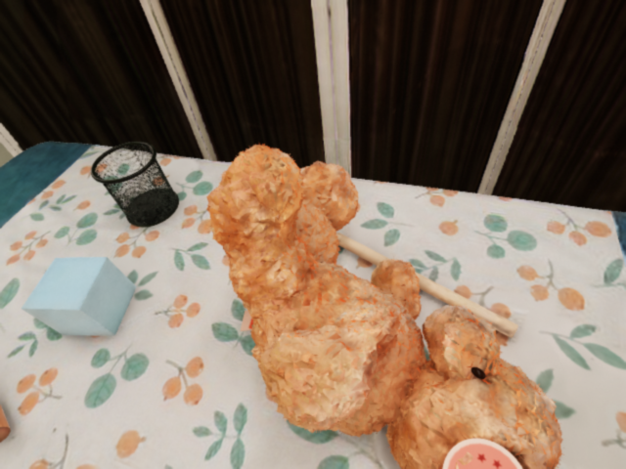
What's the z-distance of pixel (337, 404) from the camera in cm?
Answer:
23.0
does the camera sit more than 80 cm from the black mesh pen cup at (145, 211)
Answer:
No
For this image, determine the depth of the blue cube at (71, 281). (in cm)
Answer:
39.8
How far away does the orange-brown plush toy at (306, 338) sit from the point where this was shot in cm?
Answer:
24.7
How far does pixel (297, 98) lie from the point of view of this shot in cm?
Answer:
78.9
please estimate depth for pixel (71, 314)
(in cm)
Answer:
38.3
